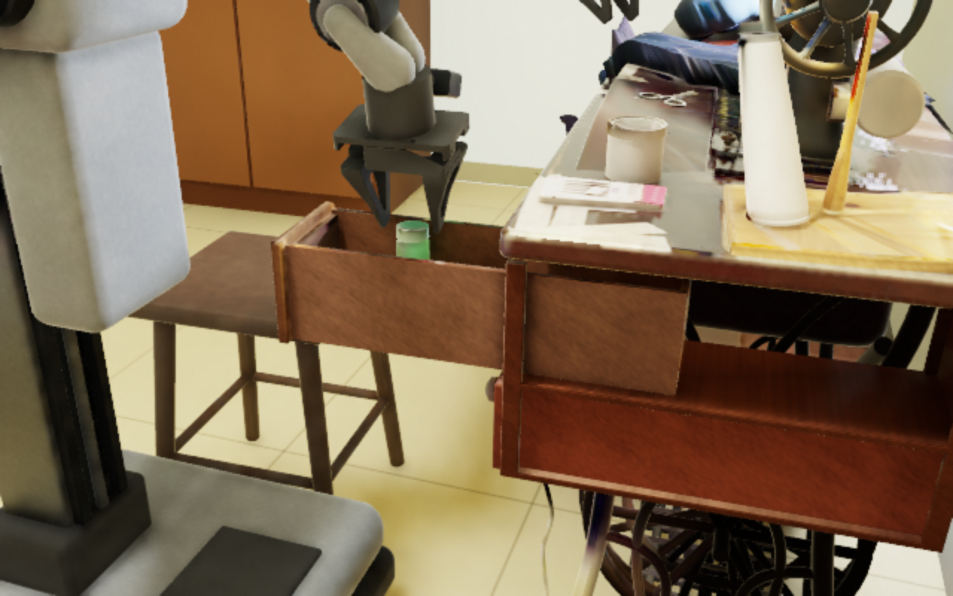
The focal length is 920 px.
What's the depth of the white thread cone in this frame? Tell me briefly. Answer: The white thread cone sits about 27.0 inches away.
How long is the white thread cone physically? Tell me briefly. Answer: Roughly 5.6 inches.
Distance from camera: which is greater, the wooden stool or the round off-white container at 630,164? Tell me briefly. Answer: The wooden stool is further.
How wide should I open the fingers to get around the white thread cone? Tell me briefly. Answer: Best guess: 1.5 inches.
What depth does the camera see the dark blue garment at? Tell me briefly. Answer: The dark blue garment sits about 43.6 inches away.
